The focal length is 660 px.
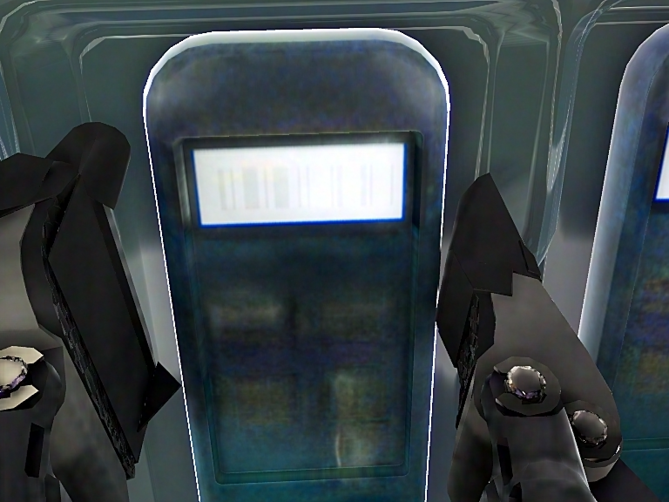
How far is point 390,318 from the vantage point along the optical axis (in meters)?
0.13

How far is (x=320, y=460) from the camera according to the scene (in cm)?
14.8

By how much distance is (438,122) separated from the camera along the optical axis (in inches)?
4.46

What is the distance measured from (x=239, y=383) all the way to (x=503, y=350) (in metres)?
0.06

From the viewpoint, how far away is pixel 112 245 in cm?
10.7

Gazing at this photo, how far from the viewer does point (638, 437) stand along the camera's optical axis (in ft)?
0.51

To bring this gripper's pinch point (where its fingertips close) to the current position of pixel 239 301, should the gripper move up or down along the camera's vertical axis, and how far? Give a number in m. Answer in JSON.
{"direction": "down", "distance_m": 0.019}

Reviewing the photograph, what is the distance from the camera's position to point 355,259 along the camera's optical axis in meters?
0.13

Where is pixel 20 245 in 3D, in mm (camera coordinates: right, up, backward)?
(-40, 1, -84)

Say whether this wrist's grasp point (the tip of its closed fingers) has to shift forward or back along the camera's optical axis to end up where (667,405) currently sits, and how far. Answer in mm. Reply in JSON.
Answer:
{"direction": "forward", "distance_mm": 19}

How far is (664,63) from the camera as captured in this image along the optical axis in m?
0.12

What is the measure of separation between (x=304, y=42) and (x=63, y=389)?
6.4cm

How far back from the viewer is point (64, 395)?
0.264ft

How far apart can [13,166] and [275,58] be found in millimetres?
43

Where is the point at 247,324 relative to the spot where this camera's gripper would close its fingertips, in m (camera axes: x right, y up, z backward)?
(-0.010, -0.023, 0.000)

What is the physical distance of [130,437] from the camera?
11.9 centimetres

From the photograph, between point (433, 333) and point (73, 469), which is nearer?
point (73, 469)

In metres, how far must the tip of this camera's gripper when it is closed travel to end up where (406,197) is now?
0.02

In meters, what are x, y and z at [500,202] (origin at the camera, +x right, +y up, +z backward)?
(0.030, 0.009, -0.120)

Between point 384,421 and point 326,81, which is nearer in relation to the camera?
point 326,81

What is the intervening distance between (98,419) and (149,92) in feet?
0.17

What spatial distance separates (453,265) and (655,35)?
0.06 metres

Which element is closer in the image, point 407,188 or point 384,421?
point 407,188

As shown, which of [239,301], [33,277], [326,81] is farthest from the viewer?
[239,301]

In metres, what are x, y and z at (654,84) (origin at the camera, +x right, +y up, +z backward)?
(0.056, 0.029, -0.116)

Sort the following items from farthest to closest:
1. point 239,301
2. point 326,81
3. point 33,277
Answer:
point 239,301, point 326,81, point 33,277
